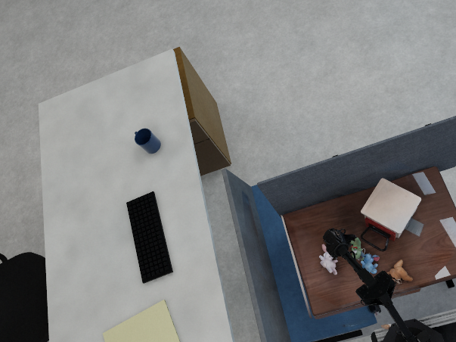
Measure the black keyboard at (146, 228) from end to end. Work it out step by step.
Real span ≈ 35.9 cm
Endpoints: (139, 196), (158, 278)
Span in pixels = √((158 - 139)² + (278 - 196)²) = 84 px
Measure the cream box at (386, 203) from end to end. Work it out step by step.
Real span ≈ 15.3 cm
Endpoints: (371, 194), (410, 218)
Span in pixels = √((410 - 371)² + (218 - 194)²) = 46 px
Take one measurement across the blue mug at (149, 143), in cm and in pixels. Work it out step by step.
Real span ≈ 11.9 cm
Endpoints: (137, 131), (157, 151)
Span in pixels = √((157 - 137)² + (151 - 131)²) = 28 px
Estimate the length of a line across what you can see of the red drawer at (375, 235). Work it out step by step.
Real span ≈ 8.7 cm
Endpoints: (370, 245), (382, 224)
Span in pixels = √((382 - 370)² + (245 - 224)²) = 24 px
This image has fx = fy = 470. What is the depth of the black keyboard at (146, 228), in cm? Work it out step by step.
Depth = focal length × real span / span in pixels = 470 × 35.9 / 84 = 200.9 cm
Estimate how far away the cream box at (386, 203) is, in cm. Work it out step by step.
Depth = focal length × real span / span in pixels = 470 × 15.3 / 46 = 156.3 cm
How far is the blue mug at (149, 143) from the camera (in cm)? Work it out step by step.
Depth = focal length × real span / span in pixels = 470 × 11.9 / 28 = 199.8 cm
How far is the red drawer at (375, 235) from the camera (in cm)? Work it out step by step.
Depth = focal length × real span / span in pixels = 470 × 8.7 / 24 = 170.4 cm
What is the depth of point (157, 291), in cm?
179.3
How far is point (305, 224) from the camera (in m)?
1.774
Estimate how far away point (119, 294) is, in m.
1.838
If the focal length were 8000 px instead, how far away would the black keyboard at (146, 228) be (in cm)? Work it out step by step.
Depth = focal length × real span / span in pixels = 8000 × 35.9 / 84 = 3419.0 cm
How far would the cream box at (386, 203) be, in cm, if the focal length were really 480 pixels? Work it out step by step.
Depth = focal length × real span / span in pixels = 480 × 15.3 / 46 = 159.7 cm
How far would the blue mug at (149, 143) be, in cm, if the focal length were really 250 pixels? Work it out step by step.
Depth = focal length × real span / span in pixels = 250 × 11.9 / 28 = 106.2 cm
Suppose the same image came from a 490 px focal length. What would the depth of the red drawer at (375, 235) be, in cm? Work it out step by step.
Depth = focal length × real span / span in pixels = 490 × 8.7 / 24 = 177.6 cm
